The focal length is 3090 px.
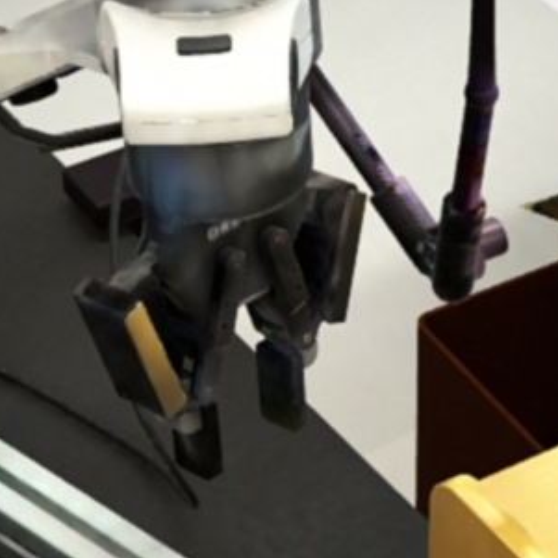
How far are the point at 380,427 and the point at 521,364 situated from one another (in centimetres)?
61.9

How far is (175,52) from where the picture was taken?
3.762ft

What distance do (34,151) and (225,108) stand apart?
0.822m

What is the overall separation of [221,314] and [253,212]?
5.0cm

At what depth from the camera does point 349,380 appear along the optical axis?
2.841 metres

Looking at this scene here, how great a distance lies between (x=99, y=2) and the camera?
3.892 feet

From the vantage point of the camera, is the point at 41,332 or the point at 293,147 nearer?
the point at 293,147

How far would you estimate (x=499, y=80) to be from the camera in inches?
126.30

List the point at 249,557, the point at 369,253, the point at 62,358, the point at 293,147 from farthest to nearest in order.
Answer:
1. the point at 369,253
2. the point at 62,358
3. the point at 249,557
4. the point at 293,147

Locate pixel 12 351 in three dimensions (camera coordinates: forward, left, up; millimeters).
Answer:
(1788, 154, -42)

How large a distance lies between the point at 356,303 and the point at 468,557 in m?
1.704

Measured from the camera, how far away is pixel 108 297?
3.972ft

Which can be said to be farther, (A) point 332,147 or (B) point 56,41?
(A) point 332,147

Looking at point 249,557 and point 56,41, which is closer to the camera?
point 56,41

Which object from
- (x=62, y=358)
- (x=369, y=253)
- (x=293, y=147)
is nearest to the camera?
(x=293, y=147)

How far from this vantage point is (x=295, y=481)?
1.694 meters

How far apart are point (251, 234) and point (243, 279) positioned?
19mm

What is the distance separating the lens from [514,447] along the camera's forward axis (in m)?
2.023

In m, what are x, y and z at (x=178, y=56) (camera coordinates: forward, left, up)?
(1.145, 0.037, 0.082)

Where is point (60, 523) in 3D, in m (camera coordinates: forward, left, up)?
(1.598, 0.113, -0.127)

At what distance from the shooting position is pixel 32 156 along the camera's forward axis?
1.936 meters

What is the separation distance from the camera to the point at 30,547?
160.4 centimetres

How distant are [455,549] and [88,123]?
1965 millimetres
